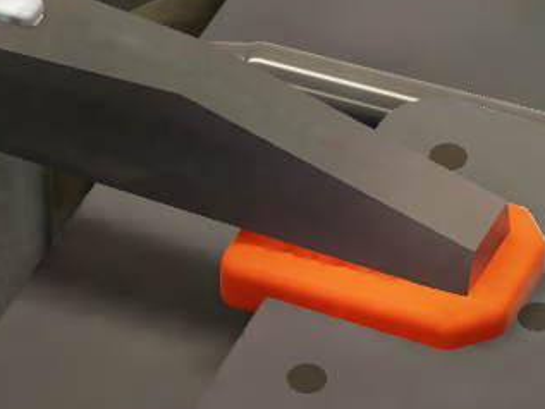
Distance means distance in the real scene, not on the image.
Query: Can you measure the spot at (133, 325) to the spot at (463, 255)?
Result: approximately 60 mm
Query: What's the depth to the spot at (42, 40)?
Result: approximately 762 mm
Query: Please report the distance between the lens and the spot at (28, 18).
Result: approximately 762 mm
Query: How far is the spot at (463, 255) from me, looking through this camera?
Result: approximately 751 mm
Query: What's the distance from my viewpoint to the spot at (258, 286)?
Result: approximately 762 mm
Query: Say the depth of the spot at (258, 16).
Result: approximately 832 mm
